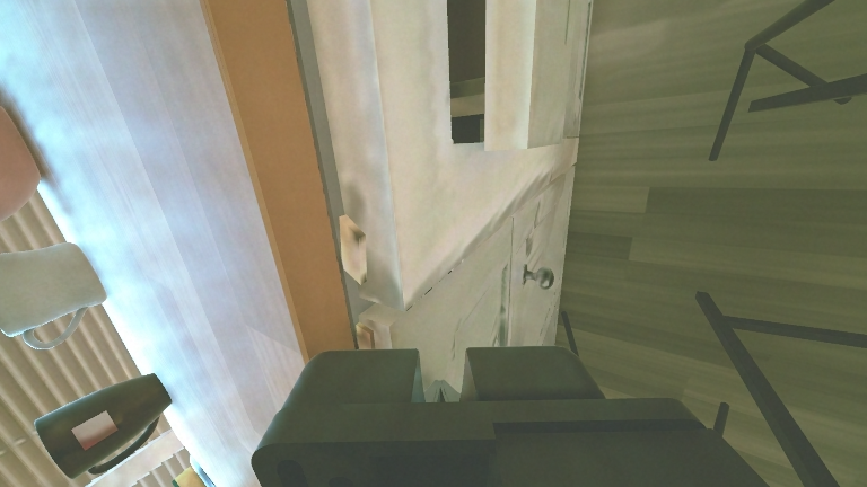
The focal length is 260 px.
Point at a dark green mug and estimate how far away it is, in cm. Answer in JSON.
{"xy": [122, 419], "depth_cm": 33.7}
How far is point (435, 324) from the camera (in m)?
0.147
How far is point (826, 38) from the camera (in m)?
0.529
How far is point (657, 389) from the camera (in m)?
0.908
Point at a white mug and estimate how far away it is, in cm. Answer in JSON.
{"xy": [60, 274], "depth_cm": 33.0}
